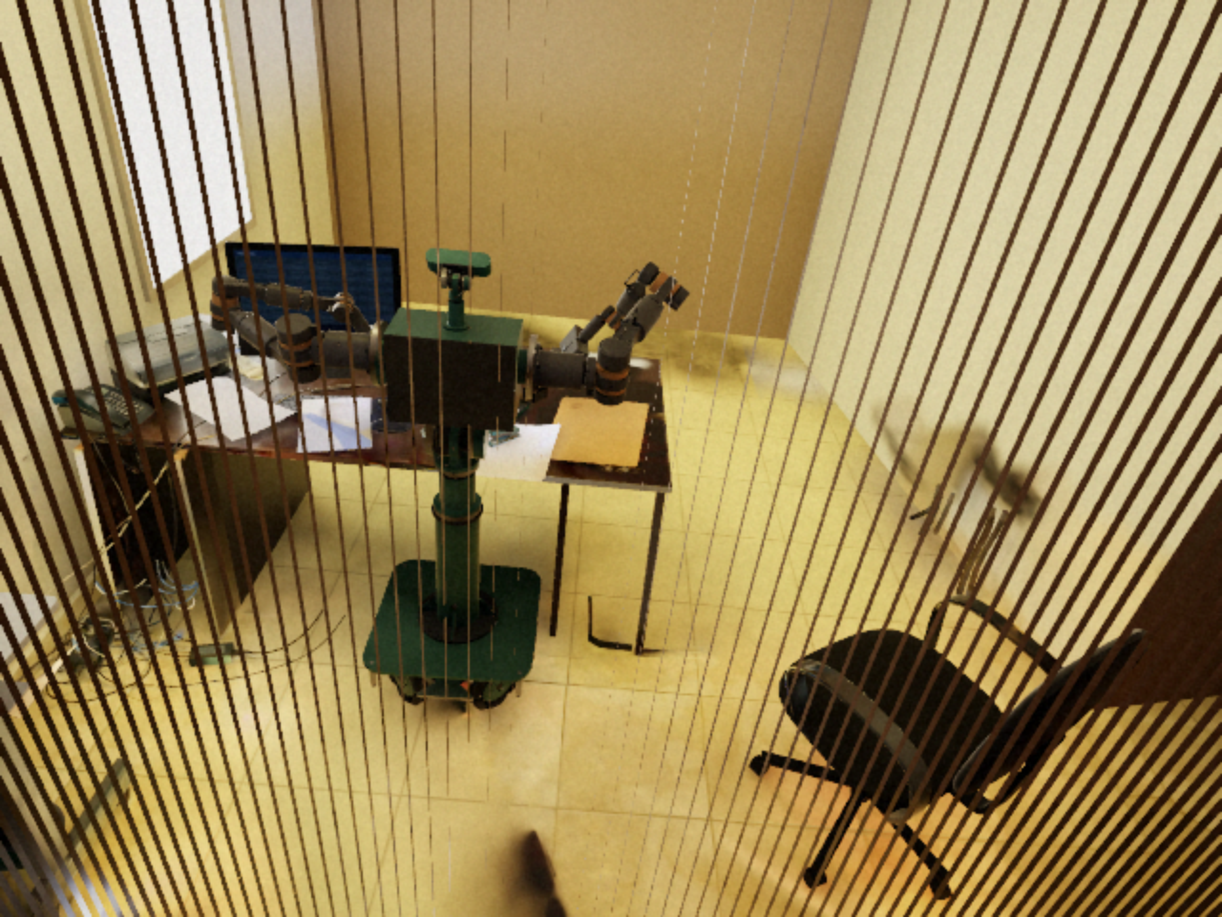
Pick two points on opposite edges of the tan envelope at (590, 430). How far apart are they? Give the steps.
Physical size ≈ 27.2 cm
Endpoints: (559, 427), (642, 436)
Size in the image = √((642 − 559)² + (436 − 427)²) = 83 px
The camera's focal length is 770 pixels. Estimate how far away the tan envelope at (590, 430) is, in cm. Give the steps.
Depth = focal length × physical size ÷ size in the image = 770 × 27.2 ÷ 83 = 252.3 cm
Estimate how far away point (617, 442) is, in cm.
246.8
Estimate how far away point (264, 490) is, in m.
2.838
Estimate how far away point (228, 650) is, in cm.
250.7
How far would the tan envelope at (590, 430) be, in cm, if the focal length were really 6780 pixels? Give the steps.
Depth = focal length × physical size ÷ size in the image = 6780 × 27.2 ÷ 83 = 2221.9 cm
